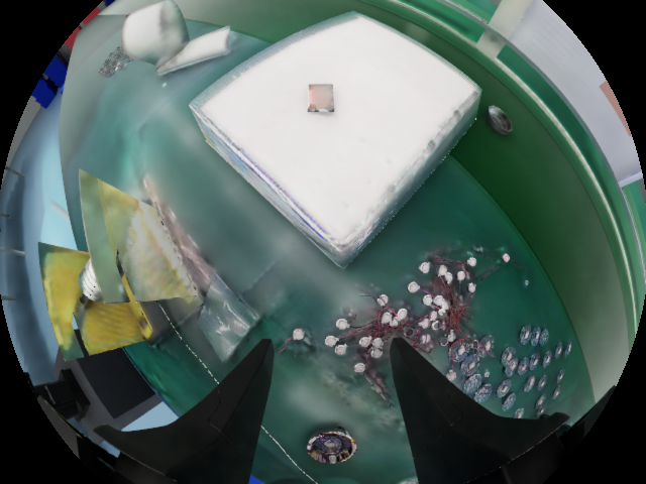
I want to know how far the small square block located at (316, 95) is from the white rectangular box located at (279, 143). 4.7 centimetres.
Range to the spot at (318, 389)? 14.2 centimetres.
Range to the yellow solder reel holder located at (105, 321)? 10.7 centimetres.
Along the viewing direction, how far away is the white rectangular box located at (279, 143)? 13.2 centimetres.
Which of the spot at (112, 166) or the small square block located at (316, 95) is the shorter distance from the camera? The small square block located at (316, 95).
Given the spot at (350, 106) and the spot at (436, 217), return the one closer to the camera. The spot at (350, 106).
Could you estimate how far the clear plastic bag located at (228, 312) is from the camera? 14.7 centimetres.
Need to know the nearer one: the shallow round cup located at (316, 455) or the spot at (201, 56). The shallow round cup located at (316, 455).
